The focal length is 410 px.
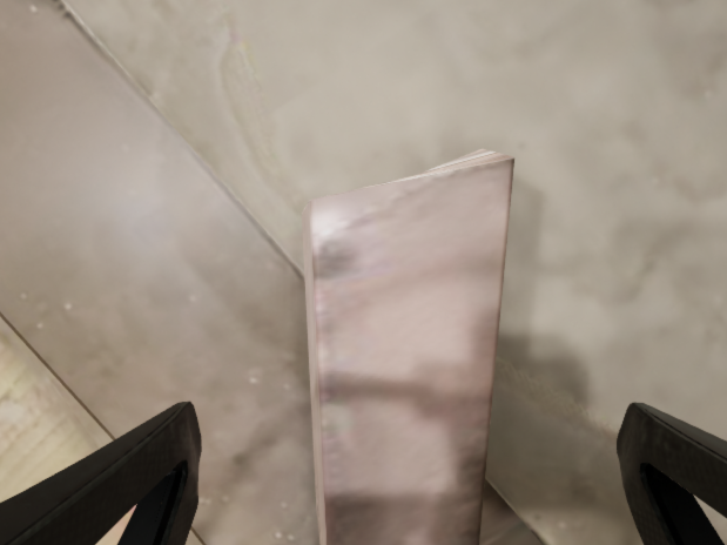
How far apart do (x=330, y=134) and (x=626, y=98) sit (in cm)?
13.6

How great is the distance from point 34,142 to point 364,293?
17.5 cm

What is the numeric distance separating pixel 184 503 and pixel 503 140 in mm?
180

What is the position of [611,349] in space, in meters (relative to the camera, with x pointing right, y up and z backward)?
(0.119, -0.037, -0.195)

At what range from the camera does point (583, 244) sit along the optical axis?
0.19 m

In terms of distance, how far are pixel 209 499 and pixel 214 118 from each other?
18.3 centimetres

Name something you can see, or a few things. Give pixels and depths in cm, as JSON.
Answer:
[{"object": "rectangular block", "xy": [428, 308], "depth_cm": 12.8}]

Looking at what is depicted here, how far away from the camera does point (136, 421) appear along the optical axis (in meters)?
0.20

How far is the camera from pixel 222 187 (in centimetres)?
19.0

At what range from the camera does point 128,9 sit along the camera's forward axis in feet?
0.60

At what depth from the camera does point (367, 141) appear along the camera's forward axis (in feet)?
0.61

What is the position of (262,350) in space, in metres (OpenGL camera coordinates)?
(-0.048, -0.037, -0.197)

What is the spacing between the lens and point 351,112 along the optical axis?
0.610ft

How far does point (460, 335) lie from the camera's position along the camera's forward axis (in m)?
0.13

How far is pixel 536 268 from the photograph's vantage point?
7.56 inches
